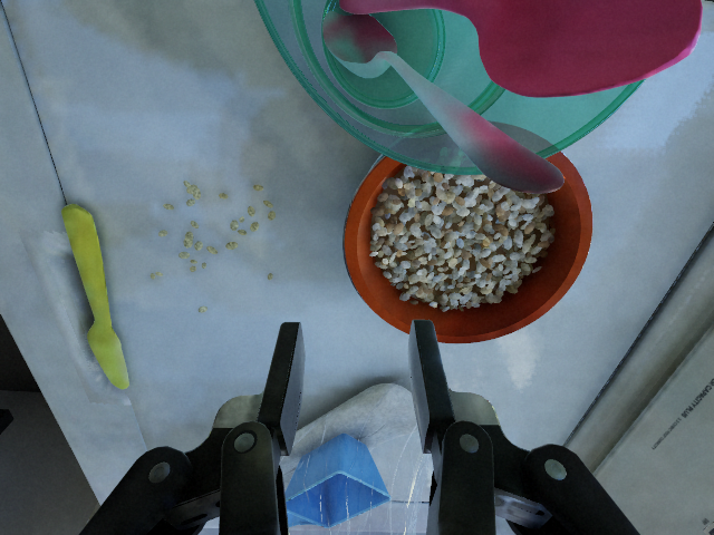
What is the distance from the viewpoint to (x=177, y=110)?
199mm

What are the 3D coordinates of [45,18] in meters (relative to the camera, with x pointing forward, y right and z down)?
(0.179, -0.156, -0.125)

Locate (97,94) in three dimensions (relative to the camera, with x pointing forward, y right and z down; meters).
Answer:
(0.196, -0.142, -0.095)

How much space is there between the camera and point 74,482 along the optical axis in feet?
4.357

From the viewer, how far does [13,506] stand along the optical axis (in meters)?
1.241

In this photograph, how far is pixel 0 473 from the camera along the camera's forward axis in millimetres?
1326

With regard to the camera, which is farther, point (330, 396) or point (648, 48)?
point (330, 396)

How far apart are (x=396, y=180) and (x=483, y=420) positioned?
107 millimetres

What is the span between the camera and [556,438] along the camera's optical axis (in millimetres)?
372

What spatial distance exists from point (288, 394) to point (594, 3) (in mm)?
121

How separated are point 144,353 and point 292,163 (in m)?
0.209

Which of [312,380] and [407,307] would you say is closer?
[407,307]

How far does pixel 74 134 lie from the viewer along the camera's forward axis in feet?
0.679

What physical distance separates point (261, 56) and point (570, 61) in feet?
0.517

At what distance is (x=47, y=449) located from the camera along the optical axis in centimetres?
141.5

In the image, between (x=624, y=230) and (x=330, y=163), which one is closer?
(x=330, y=163)

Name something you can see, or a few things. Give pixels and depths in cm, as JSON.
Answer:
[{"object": "oats", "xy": [452, 222], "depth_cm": 17.7}, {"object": "long yellow-green utensil", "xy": [108, 353], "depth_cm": 29.1}]

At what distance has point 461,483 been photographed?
8.0cm
